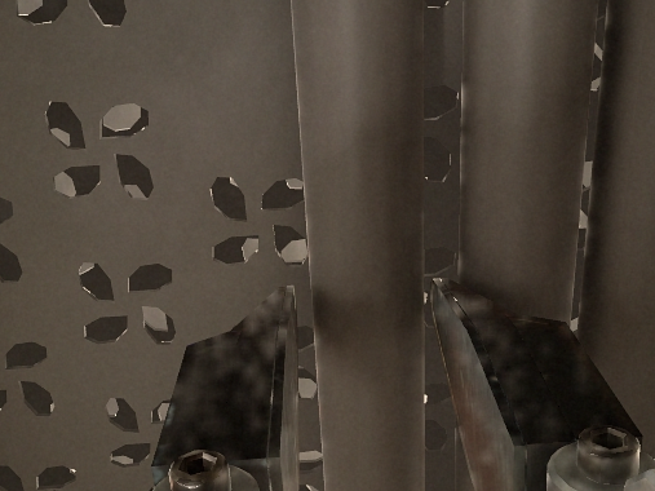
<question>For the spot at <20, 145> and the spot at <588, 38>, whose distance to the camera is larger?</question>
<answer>the spot at <20, 145></answer>
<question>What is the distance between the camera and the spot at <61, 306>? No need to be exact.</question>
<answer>15 centimeters</answer>
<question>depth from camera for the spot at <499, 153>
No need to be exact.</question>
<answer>12 centimeters</answer>
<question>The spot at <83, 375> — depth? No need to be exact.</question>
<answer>16 centimeters</answer>
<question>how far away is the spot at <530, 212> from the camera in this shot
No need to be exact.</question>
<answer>12 centimeters</answer>
